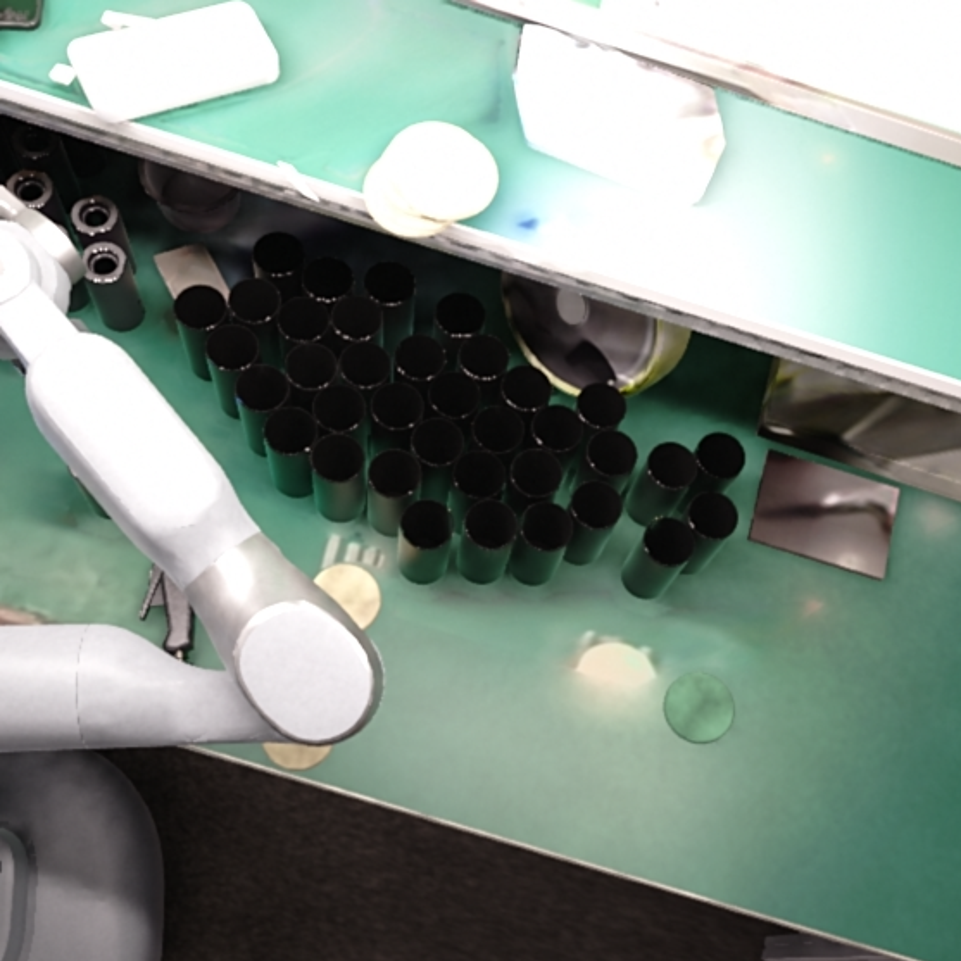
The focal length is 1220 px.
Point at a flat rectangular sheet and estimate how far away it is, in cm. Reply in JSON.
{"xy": [818, 509], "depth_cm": 137.9}
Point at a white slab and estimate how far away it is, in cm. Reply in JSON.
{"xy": [238, 47], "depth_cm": 98.5}
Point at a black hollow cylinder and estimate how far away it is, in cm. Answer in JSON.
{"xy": [199, 323], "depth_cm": 131.2}
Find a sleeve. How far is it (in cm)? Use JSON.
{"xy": [533, 540], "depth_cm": 132.8}
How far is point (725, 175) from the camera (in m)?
1.043
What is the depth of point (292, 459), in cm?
120.9
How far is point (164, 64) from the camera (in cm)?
97.1
